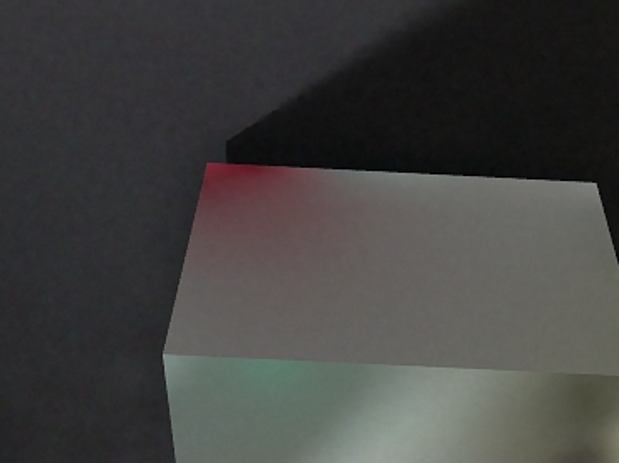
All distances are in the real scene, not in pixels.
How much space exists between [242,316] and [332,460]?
1.1 cm

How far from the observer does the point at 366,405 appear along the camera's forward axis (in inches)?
3.18

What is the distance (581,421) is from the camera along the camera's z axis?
8.1 cm

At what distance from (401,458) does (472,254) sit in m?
0.015

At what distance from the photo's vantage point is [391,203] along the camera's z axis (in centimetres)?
9.4

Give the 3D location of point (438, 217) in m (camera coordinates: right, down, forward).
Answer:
(0.010, -0.001, 0.093)

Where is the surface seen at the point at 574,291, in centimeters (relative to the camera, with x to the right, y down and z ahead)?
(1.8, 0.4, 8.6)

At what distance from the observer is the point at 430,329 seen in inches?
3.22

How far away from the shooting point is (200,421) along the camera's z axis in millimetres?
82

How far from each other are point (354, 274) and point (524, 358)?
0.044 feet

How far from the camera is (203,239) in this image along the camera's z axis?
3.53 inches

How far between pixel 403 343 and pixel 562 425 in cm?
1.2

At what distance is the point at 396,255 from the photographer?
0.089 m

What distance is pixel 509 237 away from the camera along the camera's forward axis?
91 millimetres

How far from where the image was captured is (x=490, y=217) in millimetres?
93

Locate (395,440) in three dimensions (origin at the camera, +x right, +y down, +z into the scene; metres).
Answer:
(0.006, 0.014, 0.082)
